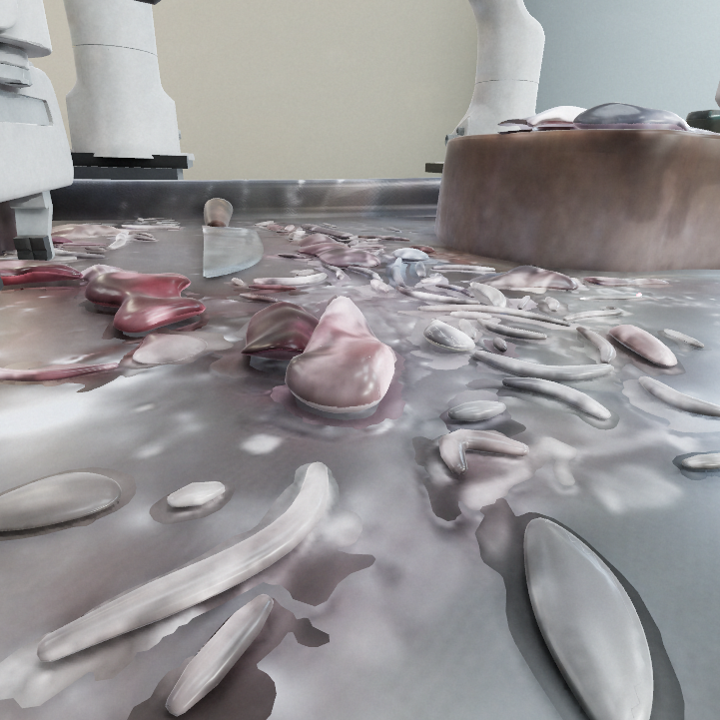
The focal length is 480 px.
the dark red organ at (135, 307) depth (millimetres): 212
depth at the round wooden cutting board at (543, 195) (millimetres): 373
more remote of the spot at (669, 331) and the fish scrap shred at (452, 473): spot at (669, 331)
